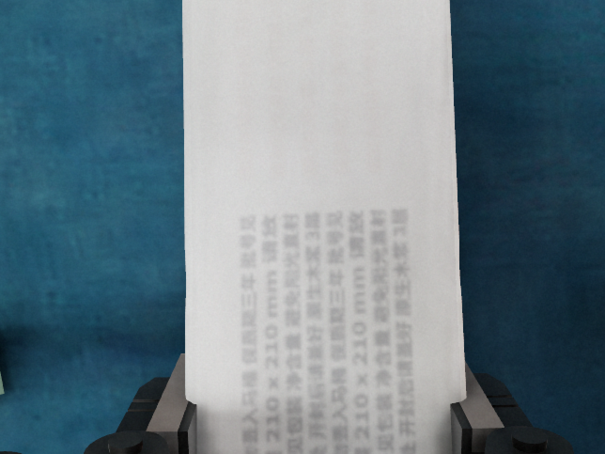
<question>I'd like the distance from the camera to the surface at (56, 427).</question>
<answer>Approx. 8.6 inches</answer>
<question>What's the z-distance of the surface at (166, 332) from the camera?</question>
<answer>Approx. 8.7 inches</answer>
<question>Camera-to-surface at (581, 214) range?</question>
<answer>Approx. 8.8 inches</answer>
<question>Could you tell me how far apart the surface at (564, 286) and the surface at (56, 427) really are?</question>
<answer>Approx. 6.0 inches</answer>
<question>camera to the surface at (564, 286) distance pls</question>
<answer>Approx. 8.7 inches</answer>
